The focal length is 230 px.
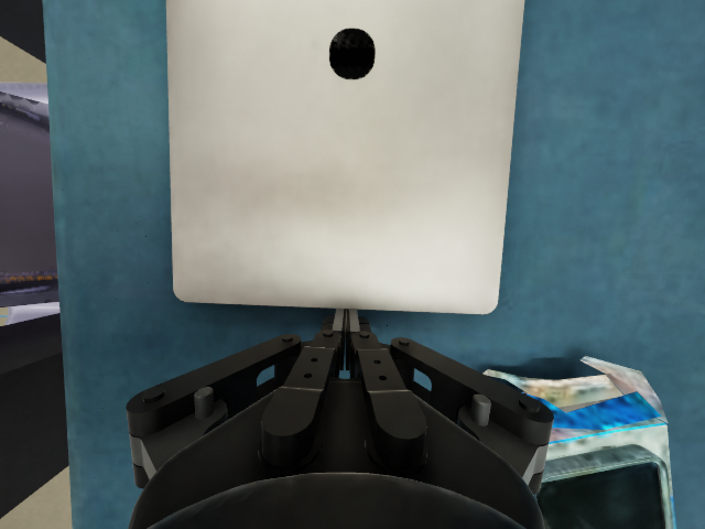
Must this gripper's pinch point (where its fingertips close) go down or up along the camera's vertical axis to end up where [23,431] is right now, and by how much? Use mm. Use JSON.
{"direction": "down", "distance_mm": 124}

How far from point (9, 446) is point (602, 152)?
566 mm

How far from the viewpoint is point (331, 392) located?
0.075 m

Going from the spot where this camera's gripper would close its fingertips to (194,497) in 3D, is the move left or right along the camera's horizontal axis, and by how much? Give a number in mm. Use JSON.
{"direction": "left", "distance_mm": 26}

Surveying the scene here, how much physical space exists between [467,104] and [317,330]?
0.176m

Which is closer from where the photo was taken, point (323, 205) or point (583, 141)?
point (323, 205)

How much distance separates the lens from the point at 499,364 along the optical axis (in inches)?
7.04

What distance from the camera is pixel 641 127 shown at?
0.546 ft

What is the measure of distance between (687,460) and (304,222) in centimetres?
35.0

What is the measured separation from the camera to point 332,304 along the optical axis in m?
0.152

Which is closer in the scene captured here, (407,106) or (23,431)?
(407,106)

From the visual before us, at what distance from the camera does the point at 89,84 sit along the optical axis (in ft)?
0.528

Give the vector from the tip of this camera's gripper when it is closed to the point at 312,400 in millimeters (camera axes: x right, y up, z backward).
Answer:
(-6, 6, 92)

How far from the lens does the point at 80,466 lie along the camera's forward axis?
182 millimetres

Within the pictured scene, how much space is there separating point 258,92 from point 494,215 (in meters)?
0.162

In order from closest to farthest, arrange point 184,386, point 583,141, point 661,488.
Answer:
point 184,386, point 661,488, point 583,141

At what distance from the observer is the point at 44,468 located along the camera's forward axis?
0.251 meters

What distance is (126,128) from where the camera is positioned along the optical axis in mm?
163

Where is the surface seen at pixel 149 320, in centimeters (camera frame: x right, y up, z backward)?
(-15.1, -4.1, -17.4)

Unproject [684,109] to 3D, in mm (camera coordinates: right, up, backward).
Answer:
(235, 110, -166)

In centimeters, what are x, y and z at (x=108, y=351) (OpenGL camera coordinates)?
(-18.2, -6.5, -17.5)

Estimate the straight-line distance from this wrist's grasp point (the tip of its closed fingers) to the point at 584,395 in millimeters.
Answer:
167

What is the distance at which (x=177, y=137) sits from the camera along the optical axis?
14.4 cm

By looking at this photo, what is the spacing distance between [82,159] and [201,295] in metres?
0.132

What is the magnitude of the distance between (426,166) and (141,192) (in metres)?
0.197

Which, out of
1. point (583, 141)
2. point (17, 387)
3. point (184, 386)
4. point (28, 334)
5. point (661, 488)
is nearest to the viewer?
point (184, 386)

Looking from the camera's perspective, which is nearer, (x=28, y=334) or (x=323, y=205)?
(x=323, y=205)
